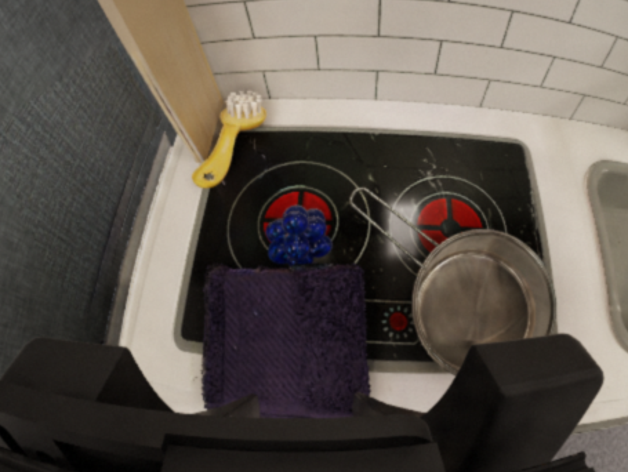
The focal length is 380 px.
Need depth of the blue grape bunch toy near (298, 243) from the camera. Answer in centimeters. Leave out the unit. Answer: 24.7
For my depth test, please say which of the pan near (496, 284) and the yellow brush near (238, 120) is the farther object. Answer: yellow brush
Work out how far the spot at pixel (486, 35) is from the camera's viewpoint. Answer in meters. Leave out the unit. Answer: 0.240
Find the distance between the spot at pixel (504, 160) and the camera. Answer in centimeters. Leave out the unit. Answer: 28.6
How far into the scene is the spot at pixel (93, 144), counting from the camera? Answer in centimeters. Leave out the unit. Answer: 32.2
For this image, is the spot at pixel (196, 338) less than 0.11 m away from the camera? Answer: No
